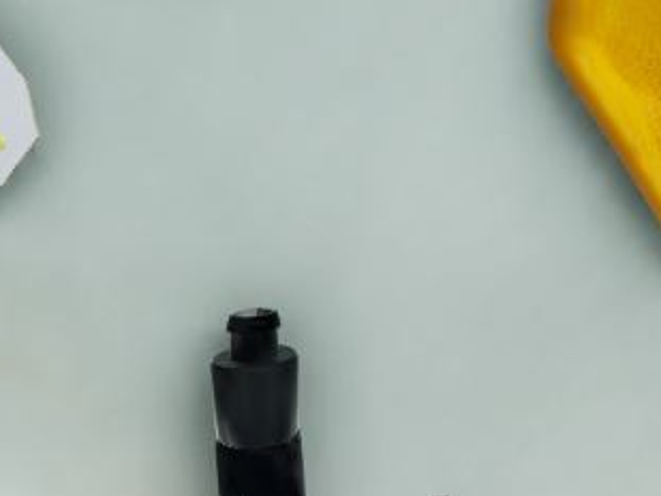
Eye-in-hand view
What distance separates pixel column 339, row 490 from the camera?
4.8 inches
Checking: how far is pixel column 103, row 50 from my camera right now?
4.2 inches
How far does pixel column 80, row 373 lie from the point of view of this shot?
4.6 inches
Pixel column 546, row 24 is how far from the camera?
4.4 inches
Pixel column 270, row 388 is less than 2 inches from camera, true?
Nope
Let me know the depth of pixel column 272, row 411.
4.1 inches
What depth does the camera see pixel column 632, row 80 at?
4.0 inches
